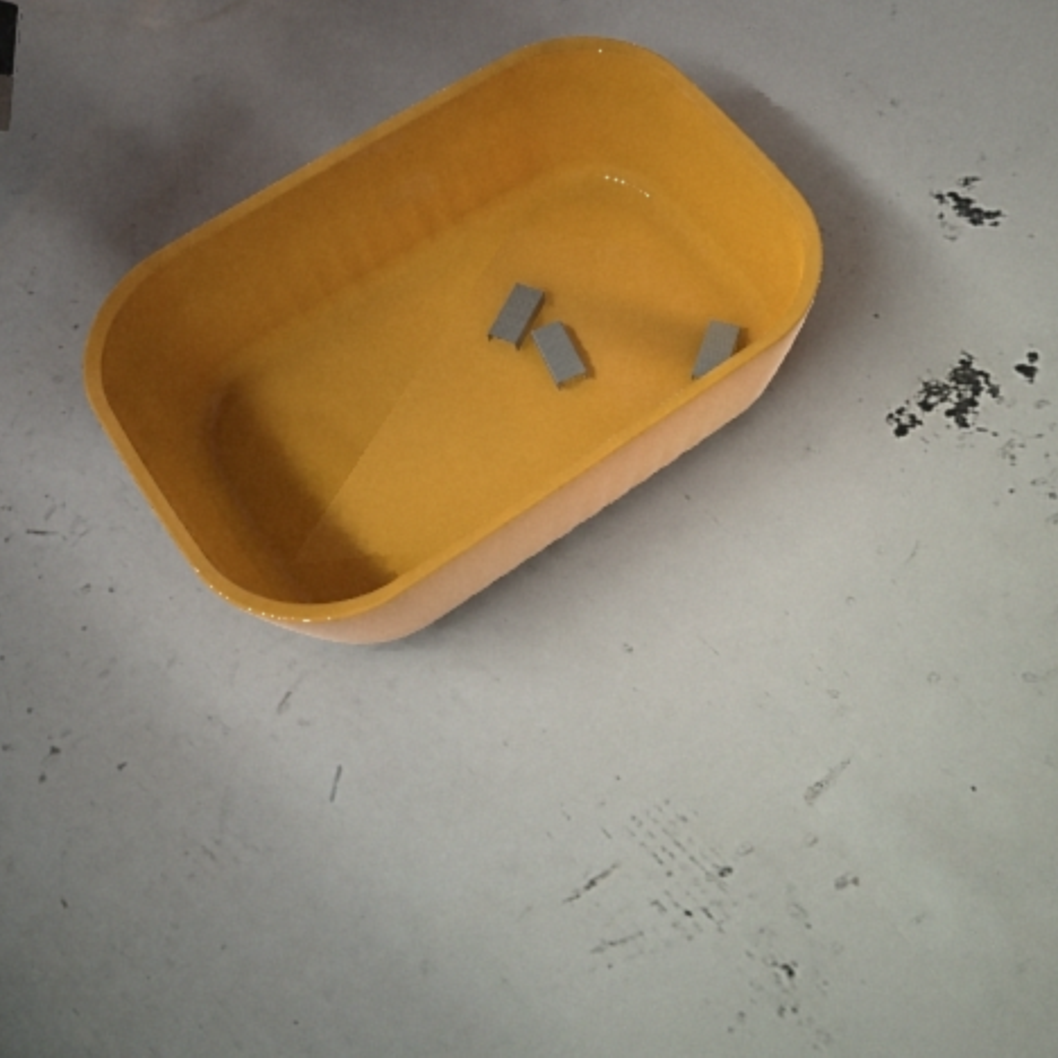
lens-to-yellow container at (322,295) distance: 49 centimetres
estimated width of the yellow container at (322,295): 17 centimetres
the yellow container at (322,295) span: 25 centimetres
